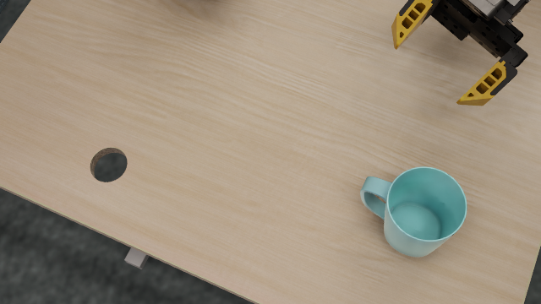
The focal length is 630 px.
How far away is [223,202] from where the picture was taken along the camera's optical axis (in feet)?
2.694

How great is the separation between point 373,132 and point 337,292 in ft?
0.730

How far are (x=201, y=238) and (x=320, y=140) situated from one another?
205 mm

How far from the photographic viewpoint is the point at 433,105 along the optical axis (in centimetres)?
86.3

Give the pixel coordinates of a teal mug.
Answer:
[415,212]

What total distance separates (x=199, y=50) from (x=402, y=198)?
36.3cm

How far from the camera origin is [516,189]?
80.8 centimetres

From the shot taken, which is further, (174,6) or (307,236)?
(174,6)

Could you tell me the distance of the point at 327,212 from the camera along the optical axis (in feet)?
2.653

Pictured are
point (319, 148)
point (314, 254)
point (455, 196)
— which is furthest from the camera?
point (319, 148)

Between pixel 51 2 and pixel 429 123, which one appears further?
pixel 51 2

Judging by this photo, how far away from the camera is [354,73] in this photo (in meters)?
0.889

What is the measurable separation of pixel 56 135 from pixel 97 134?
2.29 inches

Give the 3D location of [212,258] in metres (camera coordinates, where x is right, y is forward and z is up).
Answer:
(-0.073, 0.791, -0.134)

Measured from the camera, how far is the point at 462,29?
0.766 meters

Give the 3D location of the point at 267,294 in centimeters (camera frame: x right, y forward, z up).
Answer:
(-0.4, 77.0, -17.4)

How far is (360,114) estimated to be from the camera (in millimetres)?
863

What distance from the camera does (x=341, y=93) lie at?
0.877 meters
